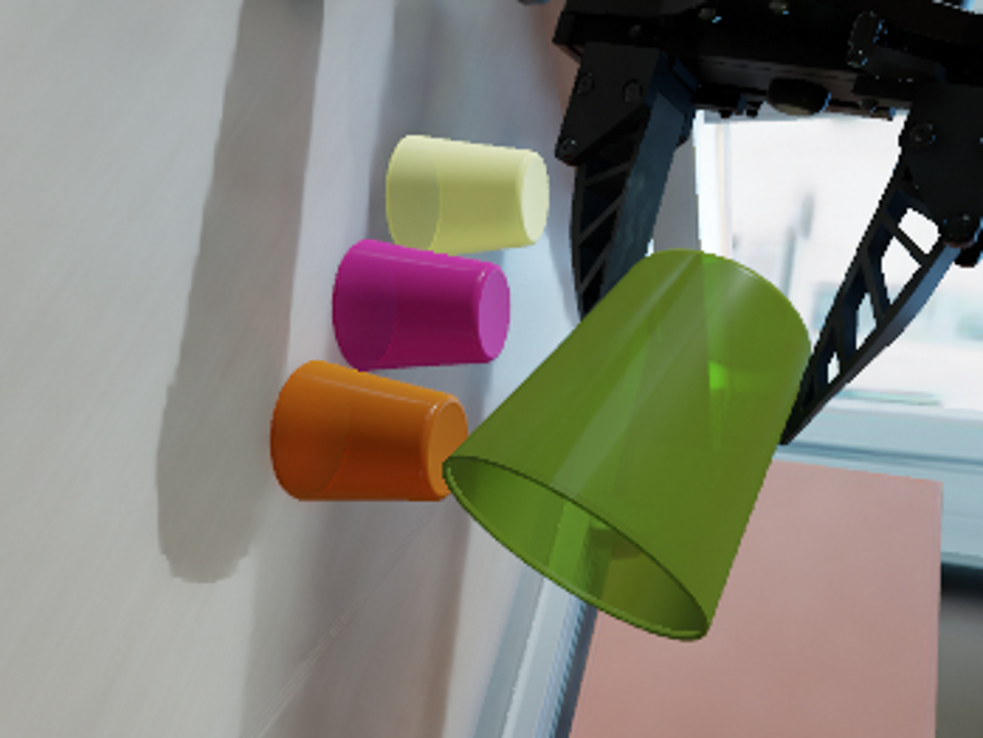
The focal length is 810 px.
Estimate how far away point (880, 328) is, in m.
0.193
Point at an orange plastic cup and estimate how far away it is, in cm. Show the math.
Pixel: (367, 412)
Edges: (270, 430), (466, 430)
Size in pixels = 466 - 270 = 196 px
Physical size ≈ 10.0 cm
Depth = focal length * physical size / size in pixels = 810 * 10.0 / 196 = 41.3 cm
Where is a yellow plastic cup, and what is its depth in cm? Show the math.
Pixel: (471, 181)
Edges: (386, 189), (546, 210)
Size in pixels = sqrt((546 - 386)^2 + (210 - 189)^2) = 161 px
Physical size ≈ 9.8 cm
Depth = focal length * physical size / size in pixels = 810 * 9.8 / 161 = 49.3 cm
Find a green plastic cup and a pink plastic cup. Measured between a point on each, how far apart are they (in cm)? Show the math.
Green plastic cup: pixel (663, 514), depth ≈ 17.2 cm
Pink plastic cup: pixel (384, 328), depth ≈ 44.0 cm
Offset in the image plane ≈ 11.5 cm
Depth offset = 44.0 - 17.2 = 26.8 cm
Straight-line distance = sqrt(offset in the image plane^2 + depth offset^2) = sqrt(11.5^2 + 26.8^2) = 29.2 cm
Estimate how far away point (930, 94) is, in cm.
18.1
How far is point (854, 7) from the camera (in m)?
0.178
